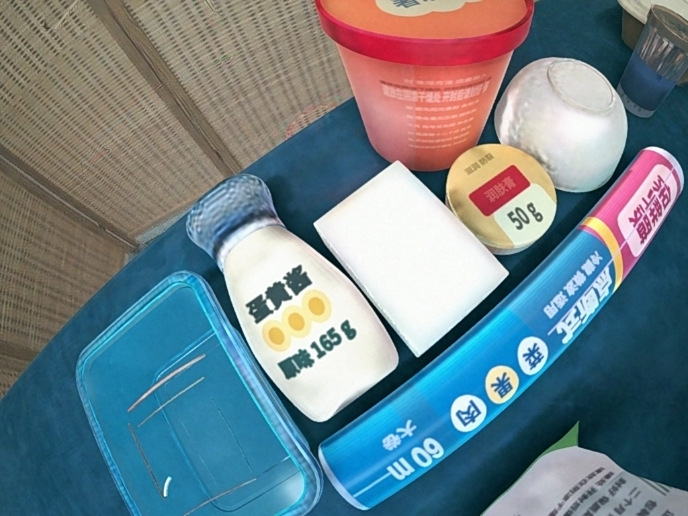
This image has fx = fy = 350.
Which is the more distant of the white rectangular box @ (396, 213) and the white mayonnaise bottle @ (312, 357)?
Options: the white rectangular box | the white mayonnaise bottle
the white rectangular box
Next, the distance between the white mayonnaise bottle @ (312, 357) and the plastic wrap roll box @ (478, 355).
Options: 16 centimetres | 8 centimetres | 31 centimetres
8 centimetres
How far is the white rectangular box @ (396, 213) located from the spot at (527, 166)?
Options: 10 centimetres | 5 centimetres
10 centimetres
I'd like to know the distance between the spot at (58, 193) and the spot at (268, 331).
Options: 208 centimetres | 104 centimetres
104 centimetres
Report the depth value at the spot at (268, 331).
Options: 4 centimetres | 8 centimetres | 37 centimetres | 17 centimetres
17 centimetres
